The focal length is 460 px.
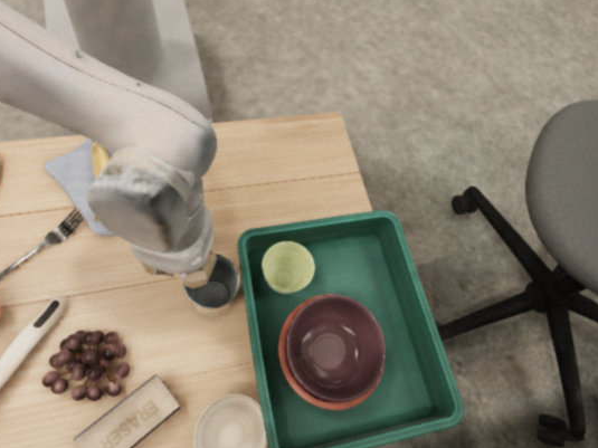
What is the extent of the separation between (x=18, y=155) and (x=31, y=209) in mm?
111

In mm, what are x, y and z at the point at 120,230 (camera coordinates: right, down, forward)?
(-161, 6, 416)

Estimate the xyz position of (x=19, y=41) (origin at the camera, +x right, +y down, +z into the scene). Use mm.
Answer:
(-215, -140, 347)

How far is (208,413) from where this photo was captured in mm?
652

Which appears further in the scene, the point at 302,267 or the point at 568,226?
the point at 568,226

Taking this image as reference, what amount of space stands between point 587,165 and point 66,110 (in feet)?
2.945

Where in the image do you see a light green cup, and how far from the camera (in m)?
(285,263), 0.777 m

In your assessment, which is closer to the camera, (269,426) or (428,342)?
(269,426)

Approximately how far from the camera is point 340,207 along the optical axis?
0.850 meters

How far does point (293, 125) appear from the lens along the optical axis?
2.987 feet

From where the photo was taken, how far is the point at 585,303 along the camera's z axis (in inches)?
46.74

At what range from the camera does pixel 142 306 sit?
28.41 inches

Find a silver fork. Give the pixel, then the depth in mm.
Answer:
(59, 237), 742 mm

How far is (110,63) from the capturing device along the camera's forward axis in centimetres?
96.1

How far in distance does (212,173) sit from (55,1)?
0.718m

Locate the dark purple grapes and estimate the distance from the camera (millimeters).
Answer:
(79, 371), 639 millimeters

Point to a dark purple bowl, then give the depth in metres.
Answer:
(334, 341), 0.727 metres

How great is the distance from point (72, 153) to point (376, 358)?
2.004ft

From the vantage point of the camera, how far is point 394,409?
2.344 ft

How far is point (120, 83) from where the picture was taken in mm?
388

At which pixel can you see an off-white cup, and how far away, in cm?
[227, 429], 66.7 cm

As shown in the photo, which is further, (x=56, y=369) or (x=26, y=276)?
(x=26, y=276)
